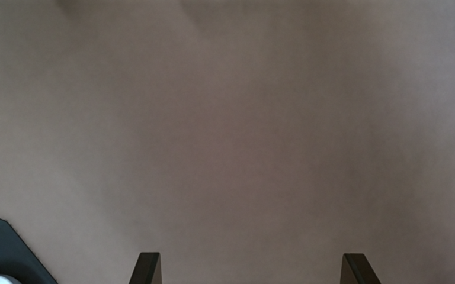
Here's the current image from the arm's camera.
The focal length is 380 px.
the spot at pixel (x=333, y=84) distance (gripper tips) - 18.6 cm.
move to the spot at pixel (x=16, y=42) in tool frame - 15.2 cm to the left, then 7.4 cm up, then 14.4 cm forward.
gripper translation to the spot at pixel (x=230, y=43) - 0.7 cm to the left, then 7.2 cm up, then 16.3 cm forward.
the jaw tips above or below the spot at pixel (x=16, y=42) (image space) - Below.
